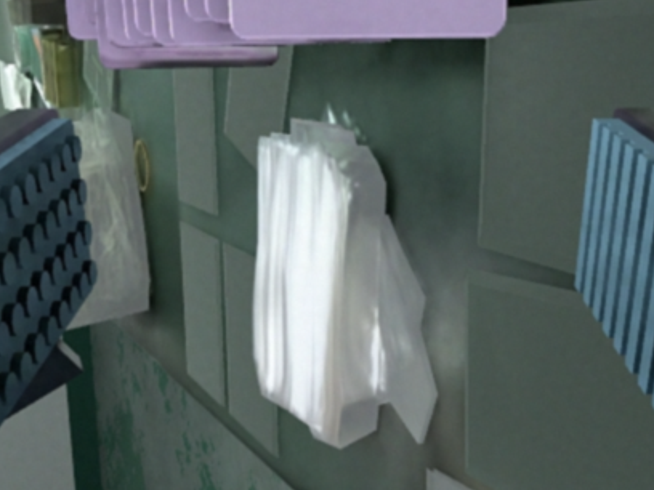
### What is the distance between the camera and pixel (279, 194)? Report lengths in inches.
12.3 in

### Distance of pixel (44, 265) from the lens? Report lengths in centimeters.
9.3 cm

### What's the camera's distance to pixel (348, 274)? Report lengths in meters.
0.282 m

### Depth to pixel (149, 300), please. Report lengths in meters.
0.576 m

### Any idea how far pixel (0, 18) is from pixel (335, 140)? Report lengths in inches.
35.5 in

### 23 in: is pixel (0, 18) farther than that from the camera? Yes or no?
yes

